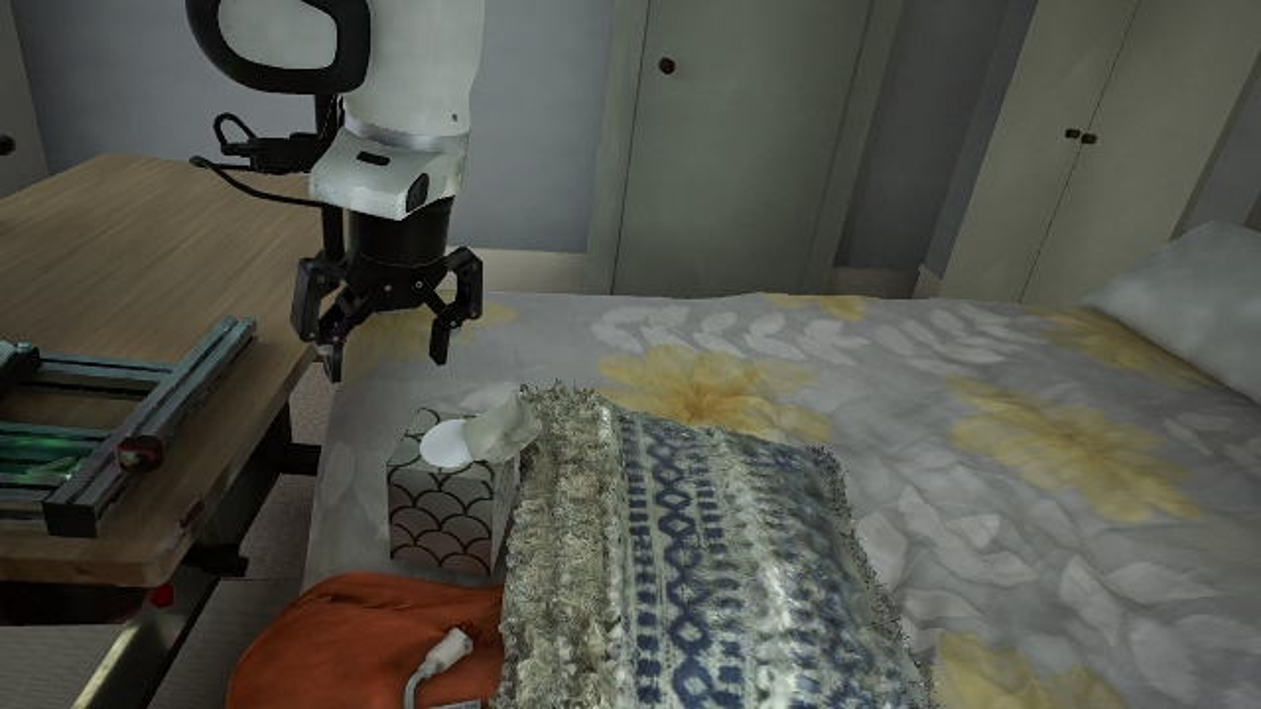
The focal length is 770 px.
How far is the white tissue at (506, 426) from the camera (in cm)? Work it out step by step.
Actual size ≈ 8.1 cm
Edges: (469, 451), (531, 411)
Size in the image = √((531 − 469)² + (451 − 411)²) = 74 px
Distance = focal length × actual size / size in the image = 770 × 8.1 / 74 = 84.3 cm
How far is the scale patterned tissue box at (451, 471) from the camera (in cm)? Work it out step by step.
Actual size ≈ 16.9 cm
Edges: (435, 566), (461, 413)
Size in the image = √((461 − 435)² + (566 − 413)²) = 155 px
Distance = focal length × actual size / size in the image = 770 × 16.9 / 155 = 84.0 cm
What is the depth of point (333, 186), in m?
0.493
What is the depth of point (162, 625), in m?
1.390
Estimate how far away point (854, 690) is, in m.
0.662
